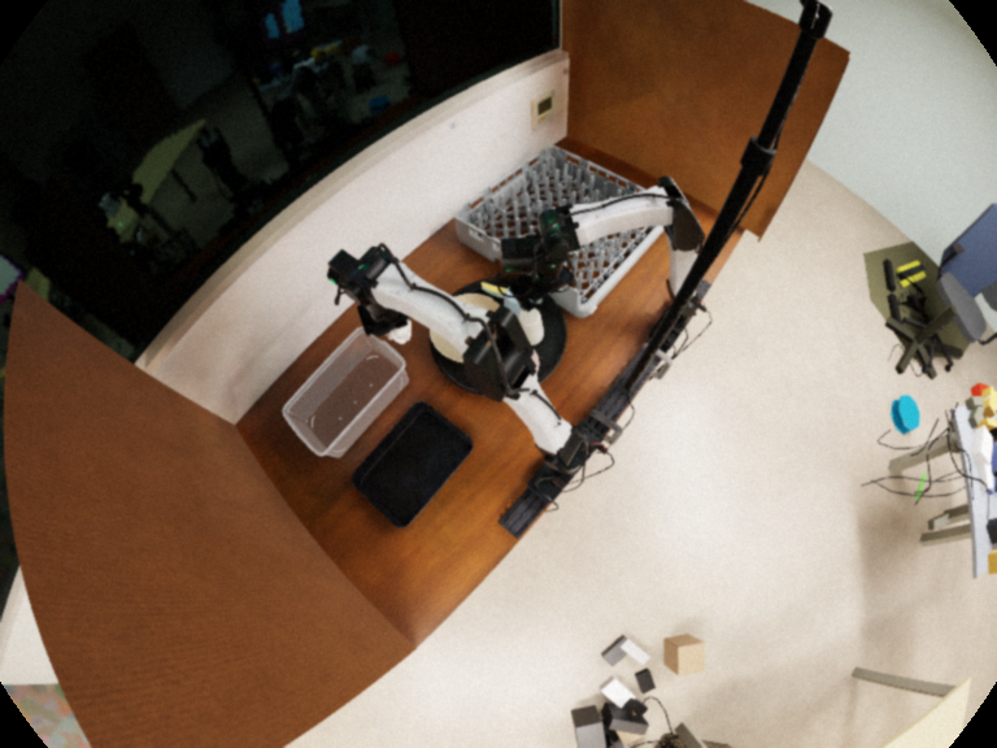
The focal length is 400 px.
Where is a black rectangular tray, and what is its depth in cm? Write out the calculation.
Pixel: (421, 469)
Edges: (375, 506), (450, 420)
Span in pixels = sqrt((450 - 375)^2 + (506 - 420)^2) = 114 px
Real span ≈ 27.4 cm
Distance from the camera = focal length * real span / span in pixels = 400 * 27.4 / 114 = 96.1 cm
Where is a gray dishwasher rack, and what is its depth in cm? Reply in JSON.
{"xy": [560, 164], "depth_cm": 131.3}
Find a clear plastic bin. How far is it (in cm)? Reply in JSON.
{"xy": [335, 414], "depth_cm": 100.7}
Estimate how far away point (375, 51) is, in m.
0.702
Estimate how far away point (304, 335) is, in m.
1.070
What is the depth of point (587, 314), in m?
1.067
